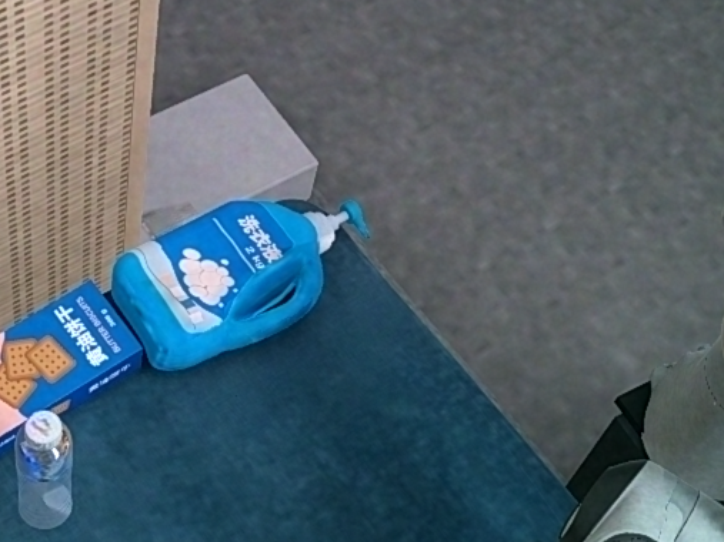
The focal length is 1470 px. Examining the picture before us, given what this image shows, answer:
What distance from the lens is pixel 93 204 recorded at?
6.784ft

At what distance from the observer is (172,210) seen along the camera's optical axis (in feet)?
7.960

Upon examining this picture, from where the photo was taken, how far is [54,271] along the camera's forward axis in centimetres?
214.4

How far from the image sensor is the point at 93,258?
2.192 meters

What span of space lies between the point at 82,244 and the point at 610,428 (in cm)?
86.9

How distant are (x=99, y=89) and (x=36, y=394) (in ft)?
1.738

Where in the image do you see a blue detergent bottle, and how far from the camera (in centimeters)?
[206, 288], 151.9 centimeters

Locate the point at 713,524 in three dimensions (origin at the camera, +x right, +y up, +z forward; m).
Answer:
(0.269, -0.195, 1.168)

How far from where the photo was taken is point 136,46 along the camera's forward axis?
1.833 m

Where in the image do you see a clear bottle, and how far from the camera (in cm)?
(37, 511), 140.2 cm

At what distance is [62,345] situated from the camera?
1.497 m

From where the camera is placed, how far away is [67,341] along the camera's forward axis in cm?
150.1

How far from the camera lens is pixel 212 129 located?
8.300ft

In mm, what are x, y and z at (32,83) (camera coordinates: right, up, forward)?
(-399, 228, 1749)
